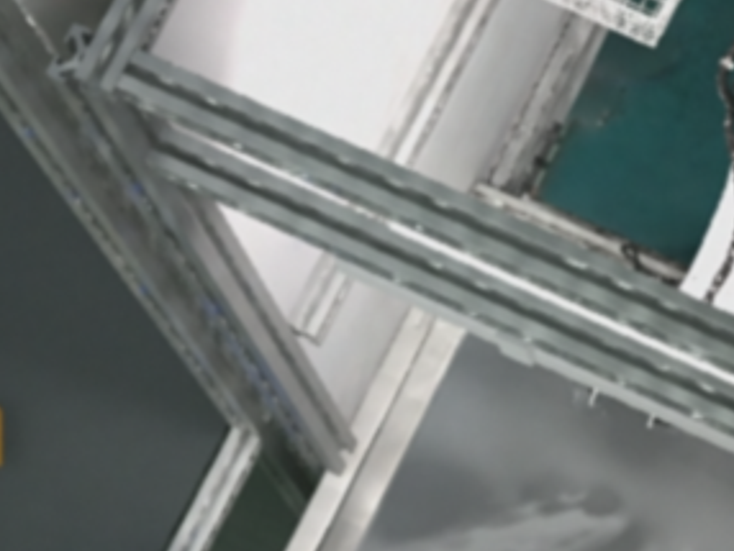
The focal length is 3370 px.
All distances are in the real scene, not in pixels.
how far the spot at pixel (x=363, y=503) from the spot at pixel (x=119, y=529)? ~0.8 ft
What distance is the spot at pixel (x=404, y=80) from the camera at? Maybe 9.7 ft.
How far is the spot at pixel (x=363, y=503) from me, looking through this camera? Looks like 10.8 ft.
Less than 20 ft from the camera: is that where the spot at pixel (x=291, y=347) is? yes
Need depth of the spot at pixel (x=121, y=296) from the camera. Somewhere near 11.2 ft.
